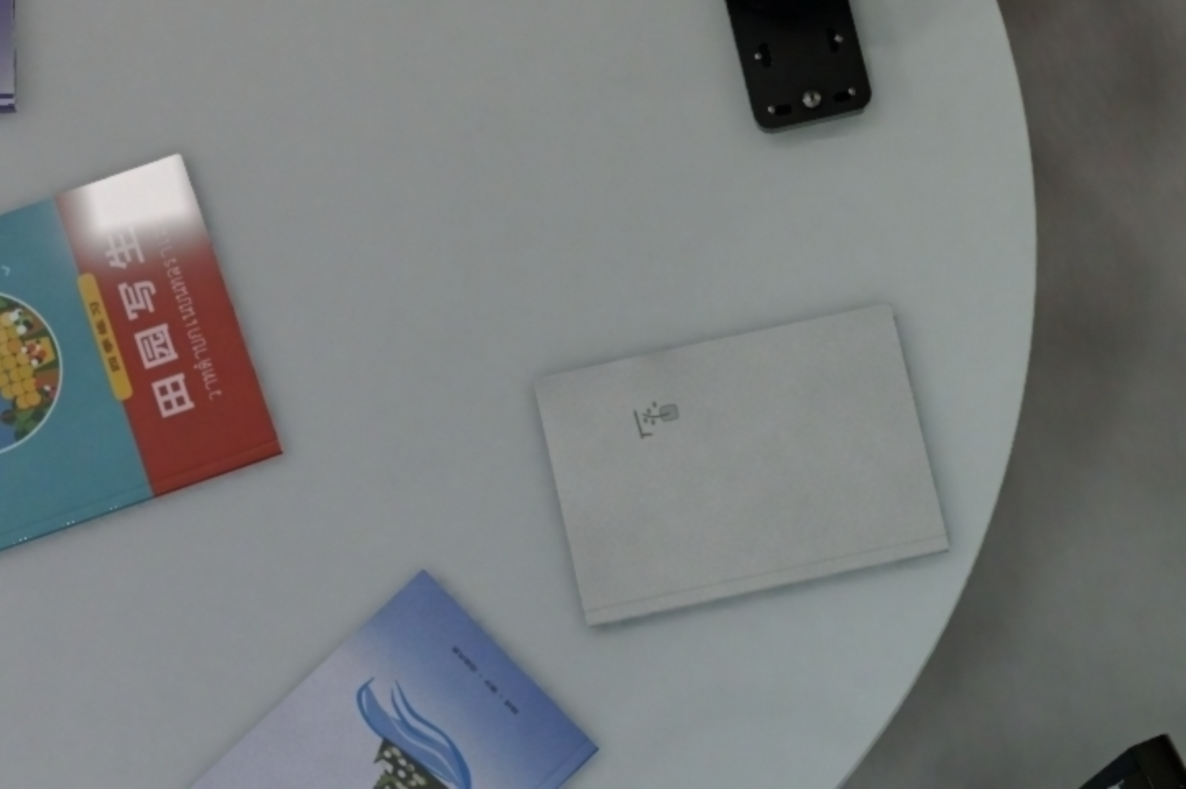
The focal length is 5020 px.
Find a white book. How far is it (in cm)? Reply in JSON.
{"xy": [770, 475], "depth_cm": 286.9}
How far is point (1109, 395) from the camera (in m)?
3.623
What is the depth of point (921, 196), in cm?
292.0
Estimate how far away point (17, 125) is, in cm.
297.4
